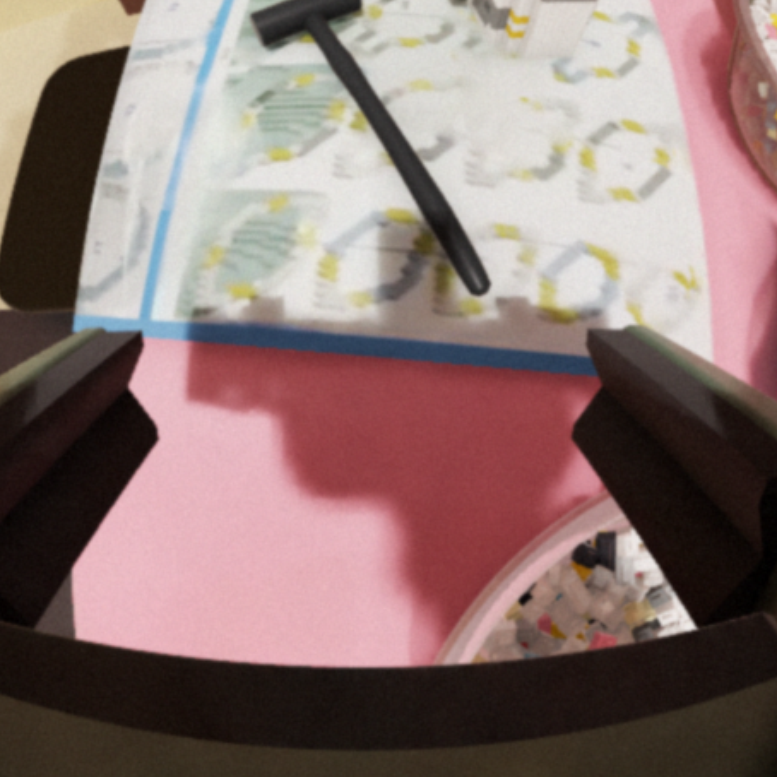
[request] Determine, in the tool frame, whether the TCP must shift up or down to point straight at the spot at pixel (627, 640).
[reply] In gripper coordinates, the vertical direction toward the spot at pixel (627, 640) is down.
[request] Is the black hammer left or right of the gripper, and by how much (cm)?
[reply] It comes to 3.6 cm to the right.
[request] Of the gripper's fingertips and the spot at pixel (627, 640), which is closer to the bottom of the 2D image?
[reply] The spot at pixel (627, 640) is closer to the bottom edge than the gripper's fingertips.
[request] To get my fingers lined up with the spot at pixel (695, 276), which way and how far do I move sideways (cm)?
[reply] It's 14.5 cm to the right.
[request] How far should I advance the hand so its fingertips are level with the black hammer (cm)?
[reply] 9.5 cm.
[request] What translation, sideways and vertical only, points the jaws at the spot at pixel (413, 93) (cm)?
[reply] Just 2.2 cm to the right and 7.4 cm up.
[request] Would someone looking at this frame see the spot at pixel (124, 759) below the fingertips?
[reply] Yes.
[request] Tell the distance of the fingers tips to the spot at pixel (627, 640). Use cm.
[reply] The gap is 13.6 cm.
